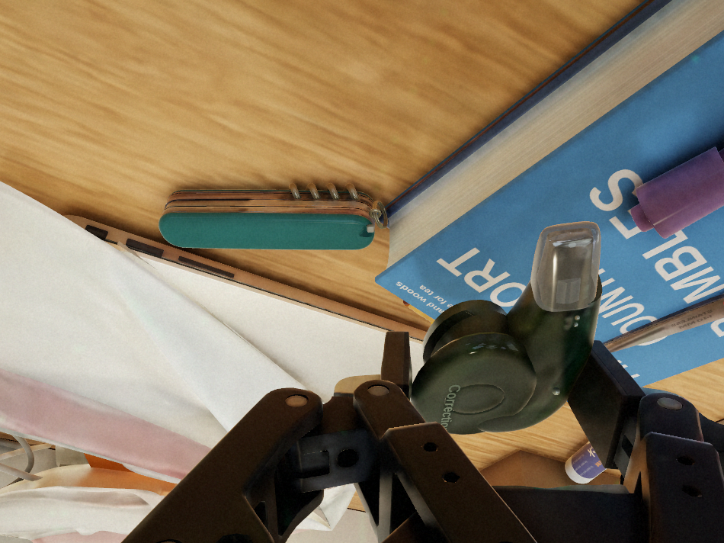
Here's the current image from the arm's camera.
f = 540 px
Say whether the teal pocket knife near (247, 207) is left of the gripper. Reply YES or NO. Answer: YES.
tcp to the teal pocket knife near (247, 207) along the approach axis, how far Answer: 0.057 m along the approach axis.
Check the distance from my fingertips to the red scissors near (698, 314). Answer: Looks like 0.108 m.
wrist view, how much up or down to line the jaws with the teal pocket knife near (247, 207)? Answer: Go 0.037 m up.
